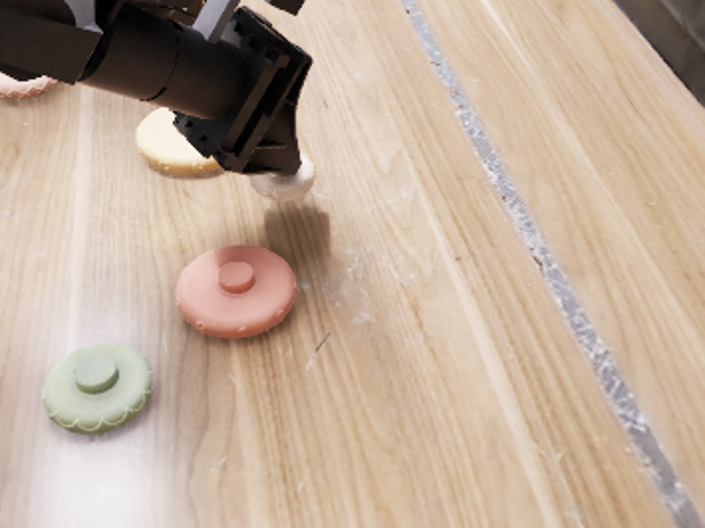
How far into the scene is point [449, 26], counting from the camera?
38.7 in
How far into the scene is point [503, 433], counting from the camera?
23.6 in
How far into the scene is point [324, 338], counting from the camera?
25.7 in
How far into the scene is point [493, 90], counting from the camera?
35.2 in
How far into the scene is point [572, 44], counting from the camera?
38.2 in
